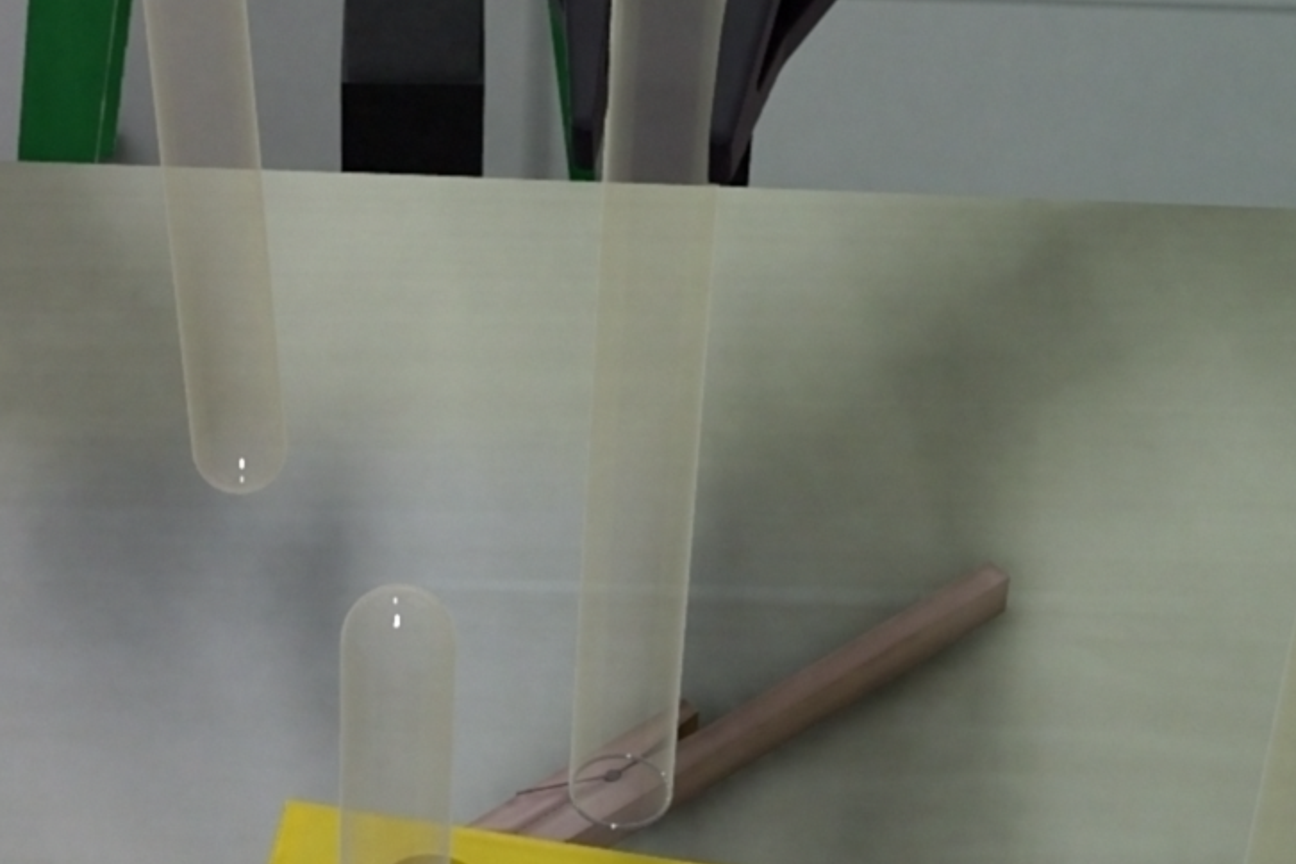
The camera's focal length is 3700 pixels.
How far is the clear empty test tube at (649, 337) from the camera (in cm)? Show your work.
True size ≈ 1.9 cm
Opposite edges: (594, 334), (706, 342)
Size in pixels = sqrt((706 - 594)^2 + (342 - 334)^2) = 112 px
Depth = focal length * true size / size in pixels = 3700 * 1.9 / 112 = 62.8 cm
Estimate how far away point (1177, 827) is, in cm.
86.1
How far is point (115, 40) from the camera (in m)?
2.130
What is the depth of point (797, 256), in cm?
101.6
